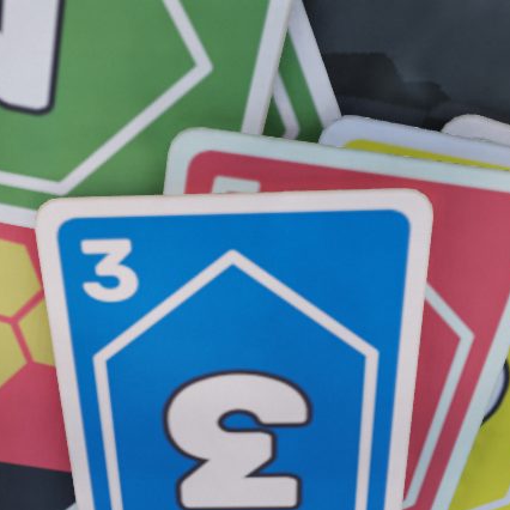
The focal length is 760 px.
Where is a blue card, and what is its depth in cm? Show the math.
Pixel: (192, 338)
Edge pixels: (57, 381), (415, 381)
Span in the image = 415 - 57 = 358 px
Real span ~ 5.6 cm
Depth = focal length * real span / span in the image = 760 * 5.6 / 358 = 11.9 cm
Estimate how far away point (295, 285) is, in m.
0.11
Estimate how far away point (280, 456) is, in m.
0.13
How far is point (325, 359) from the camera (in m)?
0.12
